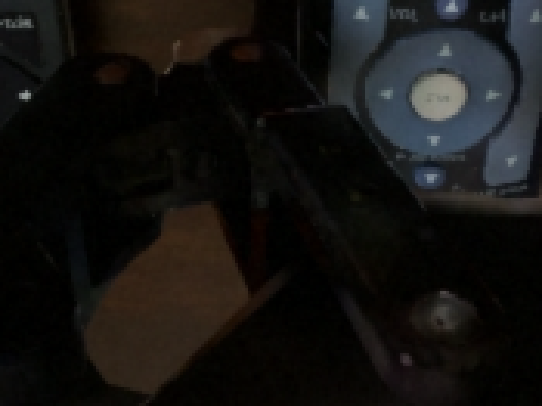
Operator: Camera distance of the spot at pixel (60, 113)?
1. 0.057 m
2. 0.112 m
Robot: 2.
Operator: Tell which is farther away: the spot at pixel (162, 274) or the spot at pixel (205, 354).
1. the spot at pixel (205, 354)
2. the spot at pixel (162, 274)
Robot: 2.
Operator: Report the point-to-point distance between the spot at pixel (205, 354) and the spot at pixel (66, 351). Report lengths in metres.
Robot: 0.013 m
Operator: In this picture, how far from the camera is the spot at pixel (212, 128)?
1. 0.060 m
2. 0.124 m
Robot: 2.
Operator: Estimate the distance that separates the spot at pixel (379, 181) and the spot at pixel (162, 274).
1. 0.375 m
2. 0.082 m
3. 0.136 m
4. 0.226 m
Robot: 3.
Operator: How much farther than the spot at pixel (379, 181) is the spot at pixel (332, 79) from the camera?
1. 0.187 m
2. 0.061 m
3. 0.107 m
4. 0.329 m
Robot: 2.
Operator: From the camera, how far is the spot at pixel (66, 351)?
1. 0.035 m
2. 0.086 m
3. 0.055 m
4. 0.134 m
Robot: 2.
